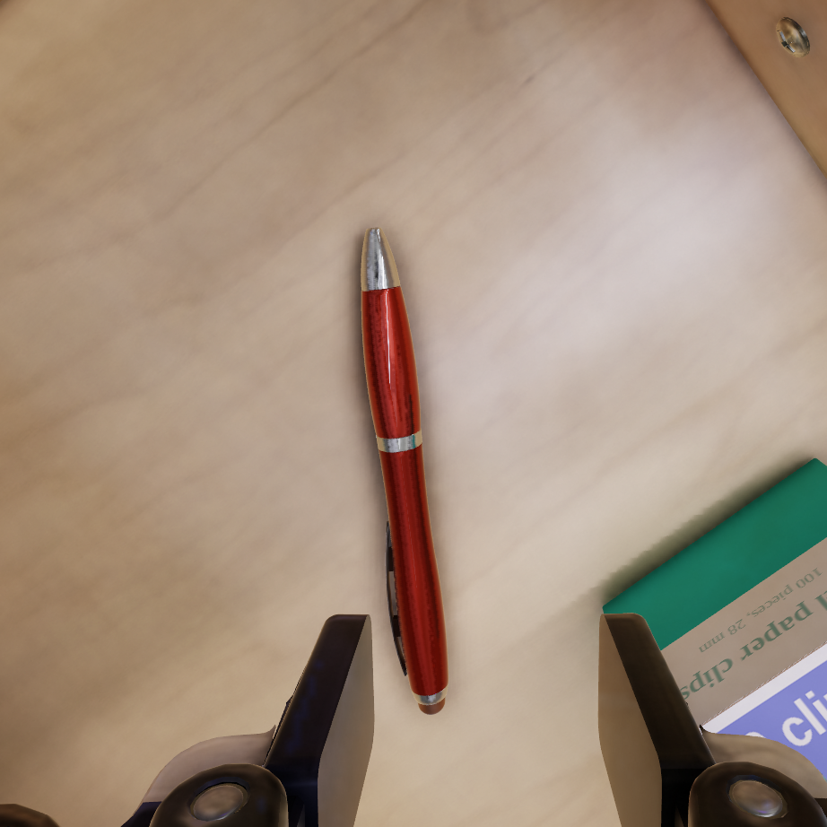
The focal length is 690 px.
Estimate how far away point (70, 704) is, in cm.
20.6
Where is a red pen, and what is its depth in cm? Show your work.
Pixel: (416, 535)
Opposite edges: (372, 228), (428, 714)
Size in the image = √((428 − 372)² + (714 − 228)²) = 489 px
Physical size ≈ 13.3 cm
Depth = focal length × physical size / size in the image = 690 × 13.3 / 489 = 18.8 cm
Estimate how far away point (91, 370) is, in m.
0.19
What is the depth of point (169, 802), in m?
0.06
